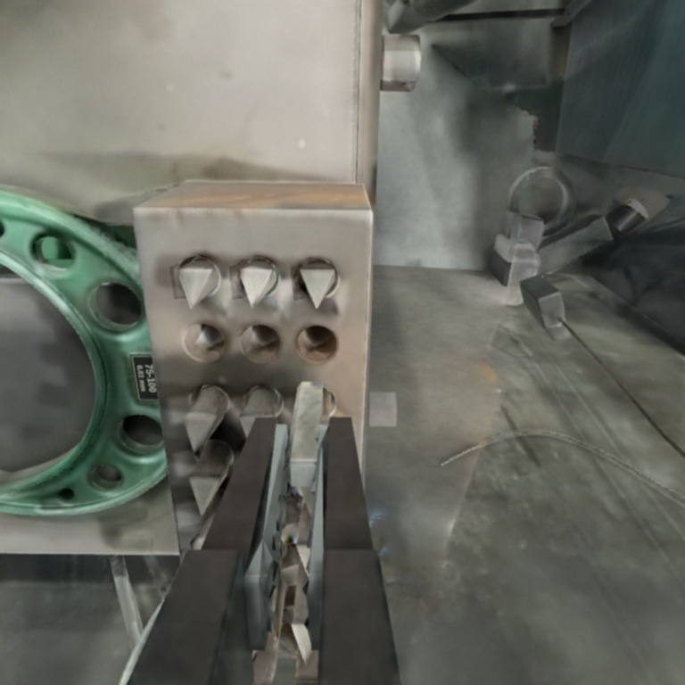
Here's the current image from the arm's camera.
Is the gripper going to be short of the green micrometer at pixel <86, 240> even after moving 7 cm in the direction it points? (yes/no)
yes
left/right + up/down from the gripper's centerline to the green micrometer at pixel <86, 240>
Use centimeters.
8 cm to the left, 2 cm up
